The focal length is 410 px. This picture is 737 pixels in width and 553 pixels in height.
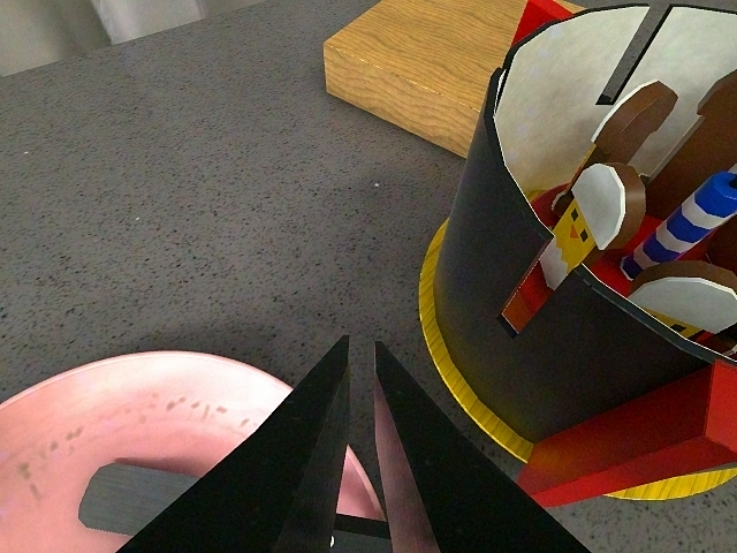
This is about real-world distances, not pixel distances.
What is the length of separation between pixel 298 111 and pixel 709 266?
1.051 feet

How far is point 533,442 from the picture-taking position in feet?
0.552

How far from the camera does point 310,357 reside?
0.242 m

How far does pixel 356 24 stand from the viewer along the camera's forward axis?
0.344m

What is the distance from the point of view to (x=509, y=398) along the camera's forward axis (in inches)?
6.12

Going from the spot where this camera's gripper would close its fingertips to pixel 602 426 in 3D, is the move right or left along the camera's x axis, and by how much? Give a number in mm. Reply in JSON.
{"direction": "right", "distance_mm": 68}

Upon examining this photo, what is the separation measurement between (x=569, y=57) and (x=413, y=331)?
15.9 cm

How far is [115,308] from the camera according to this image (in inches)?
10.10

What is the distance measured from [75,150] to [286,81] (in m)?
0.183

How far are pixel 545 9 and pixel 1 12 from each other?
459 mm

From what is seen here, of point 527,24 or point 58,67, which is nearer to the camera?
point 527,24

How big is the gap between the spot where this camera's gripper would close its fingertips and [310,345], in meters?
0.153

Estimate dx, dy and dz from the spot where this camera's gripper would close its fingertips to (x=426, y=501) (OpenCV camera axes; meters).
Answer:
(0.008, 0.007, -0.049)

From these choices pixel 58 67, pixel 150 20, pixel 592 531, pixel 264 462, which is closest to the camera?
pixel 264 462

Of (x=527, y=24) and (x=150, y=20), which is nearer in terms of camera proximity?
(x=527, y=24)

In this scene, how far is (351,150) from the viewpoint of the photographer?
1.092 ft

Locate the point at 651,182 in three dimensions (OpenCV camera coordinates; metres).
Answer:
(0.118, -0.039, 0.172)

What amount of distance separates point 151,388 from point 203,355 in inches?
1.49

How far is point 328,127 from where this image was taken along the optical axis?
347mm

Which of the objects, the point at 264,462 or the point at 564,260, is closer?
the point at 264,462

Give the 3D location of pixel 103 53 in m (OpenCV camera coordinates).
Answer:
(-0.255, -0.214, 0.394)

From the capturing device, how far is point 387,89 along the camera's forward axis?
324mm

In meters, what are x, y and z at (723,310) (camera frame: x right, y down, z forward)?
(0.100, 0.010, 0.116)

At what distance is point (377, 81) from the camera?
1.063ft

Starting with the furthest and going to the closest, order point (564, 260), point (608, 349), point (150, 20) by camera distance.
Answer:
point (150, 20)
point (564, 260)
point (608, 349)

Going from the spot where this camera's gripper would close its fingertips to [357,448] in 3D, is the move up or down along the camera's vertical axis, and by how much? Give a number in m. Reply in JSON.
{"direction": "down", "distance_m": 0.071}

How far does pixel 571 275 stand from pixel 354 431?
161 mm
